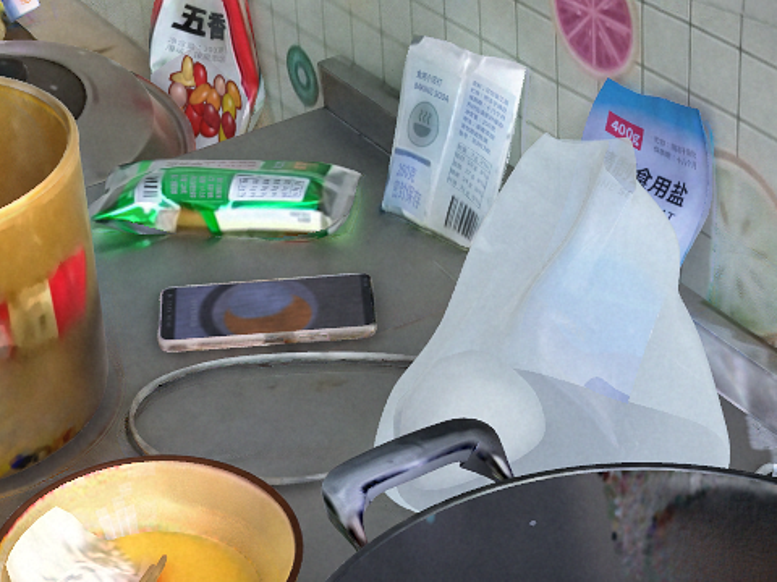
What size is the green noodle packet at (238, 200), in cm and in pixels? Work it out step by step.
Actual size ≈ 21.2 cm
Edge pixels: (95, 200), (352, 200)
Size in the image = 352 - 95 = 257 px
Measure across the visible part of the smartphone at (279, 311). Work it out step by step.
Actual size ≈ 16.4 cm
Edge pixels: (159, 320), (375, 304)
Size in the image = √((375 - 159)² + (320 - 304)²) = 217 px
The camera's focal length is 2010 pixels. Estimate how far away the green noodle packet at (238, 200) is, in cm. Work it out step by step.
Distance from the camera = focal length × actual size / size in the image = 2010 × 21.2 / 257 = 165.8 cm
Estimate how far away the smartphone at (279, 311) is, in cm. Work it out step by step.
Distance from the camera = focal length × actual size / size in the image = 2010 × 16.4 / 217 = 151.9 cm
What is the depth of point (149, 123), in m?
1.899
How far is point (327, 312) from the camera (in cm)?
150.5
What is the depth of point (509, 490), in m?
1.012
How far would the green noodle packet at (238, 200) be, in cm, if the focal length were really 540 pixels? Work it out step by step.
Distance from the camera = focal length × actual size / size in the image = 540 × 21.2 / 257 = 44.5 cm
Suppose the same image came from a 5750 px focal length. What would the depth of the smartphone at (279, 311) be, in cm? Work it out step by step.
Distance from the camera = focal length × actual size / size in the image = 5750 × 16.4 / 217 = 434.6 cm
